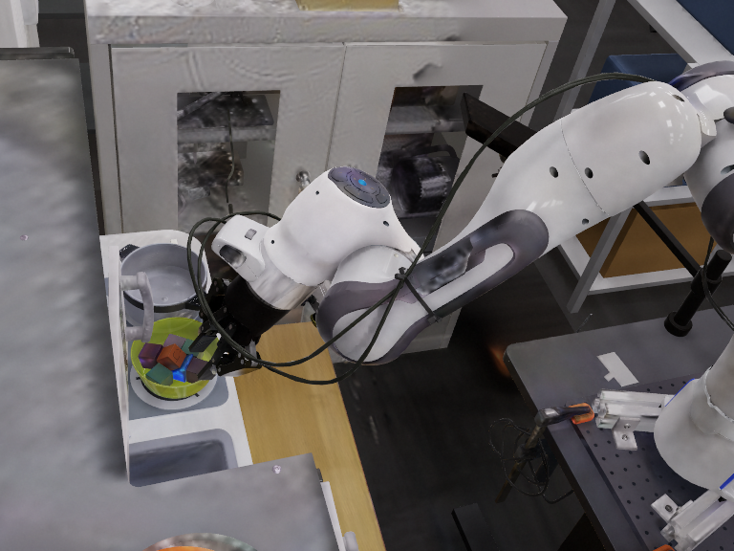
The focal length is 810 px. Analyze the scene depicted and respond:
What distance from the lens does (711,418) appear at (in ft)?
3.741

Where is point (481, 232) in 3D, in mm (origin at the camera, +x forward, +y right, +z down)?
(775, 109, -41)

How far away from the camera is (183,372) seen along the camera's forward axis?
1.093m

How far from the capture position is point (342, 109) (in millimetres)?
1626

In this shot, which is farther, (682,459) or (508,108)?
(508,108)

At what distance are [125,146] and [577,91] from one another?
141.3 centimetres

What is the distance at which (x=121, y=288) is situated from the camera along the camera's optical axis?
0.797 meters

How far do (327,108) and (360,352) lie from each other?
0.886 meters

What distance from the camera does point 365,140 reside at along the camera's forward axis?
1.701 metres

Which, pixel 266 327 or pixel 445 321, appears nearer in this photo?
pixel 266 327

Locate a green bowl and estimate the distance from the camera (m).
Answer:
(195, 387), 1.075 m

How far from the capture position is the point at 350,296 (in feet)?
2.689

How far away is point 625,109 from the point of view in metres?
0.750

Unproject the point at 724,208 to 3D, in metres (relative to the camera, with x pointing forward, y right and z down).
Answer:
(0.741, 0.328, -0.062)

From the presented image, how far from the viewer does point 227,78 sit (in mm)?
1499

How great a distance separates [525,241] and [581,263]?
1850 mm

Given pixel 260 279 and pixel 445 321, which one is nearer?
pixel 260 279

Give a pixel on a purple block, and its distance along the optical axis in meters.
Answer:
(146,360), 1.100 meters

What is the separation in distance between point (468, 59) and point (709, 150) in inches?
36.19
